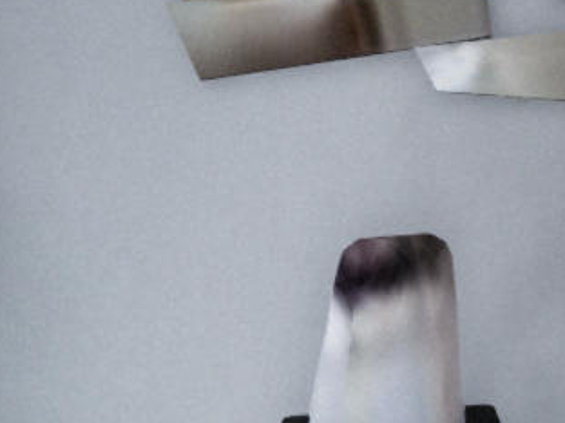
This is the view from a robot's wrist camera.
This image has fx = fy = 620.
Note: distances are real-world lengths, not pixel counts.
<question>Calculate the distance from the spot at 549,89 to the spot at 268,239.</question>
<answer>3.8 inches</answer>
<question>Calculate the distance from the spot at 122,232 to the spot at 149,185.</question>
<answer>0.7 inches</answer>
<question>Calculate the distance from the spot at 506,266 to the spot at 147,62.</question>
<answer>5.0 inches</answer>
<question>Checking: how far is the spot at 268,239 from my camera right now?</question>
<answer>7.7 inches</answer>
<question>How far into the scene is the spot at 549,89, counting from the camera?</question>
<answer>7.0 inches</answer>
